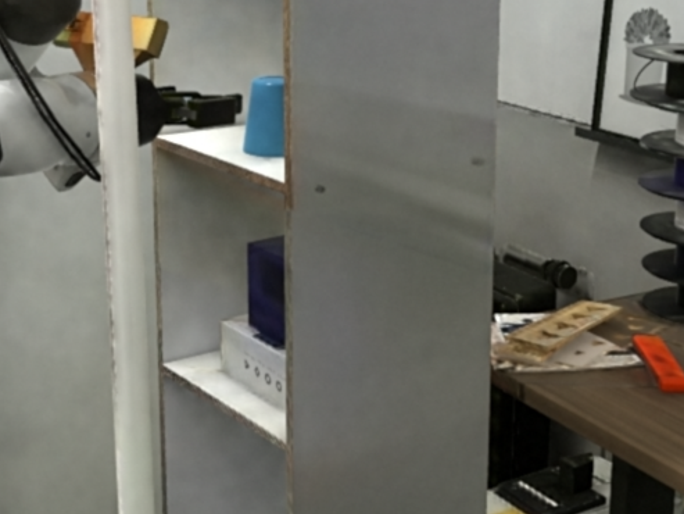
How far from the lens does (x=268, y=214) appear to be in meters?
1.781

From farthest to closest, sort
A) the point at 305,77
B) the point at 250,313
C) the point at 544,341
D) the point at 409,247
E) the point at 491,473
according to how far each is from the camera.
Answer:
the point at 491,473 → the point at 544,341 → the point at 250,313 → the point at 409,247 → the point at 305,77

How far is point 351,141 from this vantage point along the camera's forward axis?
145.4 cm

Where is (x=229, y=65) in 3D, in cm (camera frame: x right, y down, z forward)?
(-14.3, -24.2, 168.8)

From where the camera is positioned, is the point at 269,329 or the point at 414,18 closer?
the point at 414,18

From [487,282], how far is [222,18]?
466 mm

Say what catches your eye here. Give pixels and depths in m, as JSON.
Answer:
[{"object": "papers", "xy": [604, 353], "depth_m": 2.014}, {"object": "wooden plank", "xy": [548, 339], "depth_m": 1.991}, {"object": "disk dock", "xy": [548, 489], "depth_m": 2.470}, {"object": "spool", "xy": [670, 225], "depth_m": 2.202}]

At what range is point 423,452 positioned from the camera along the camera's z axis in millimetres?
1633

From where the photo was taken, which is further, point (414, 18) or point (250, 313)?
point (250, 313)

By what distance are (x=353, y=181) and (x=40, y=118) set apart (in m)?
0.397

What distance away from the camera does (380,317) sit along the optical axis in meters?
1.540

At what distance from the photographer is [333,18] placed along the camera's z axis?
1.400 m

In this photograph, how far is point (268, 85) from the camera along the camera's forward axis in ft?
5.014

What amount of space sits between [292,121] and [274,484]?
67.8 cm

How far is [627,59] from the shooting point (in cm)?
248.6

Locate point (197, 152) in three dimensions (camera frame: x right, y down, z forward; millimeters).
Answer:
(-170, -123, 1574)

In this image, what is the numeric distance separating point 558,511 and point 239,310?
87.7cm

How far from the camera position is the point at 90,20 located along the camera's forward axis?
1.313 m
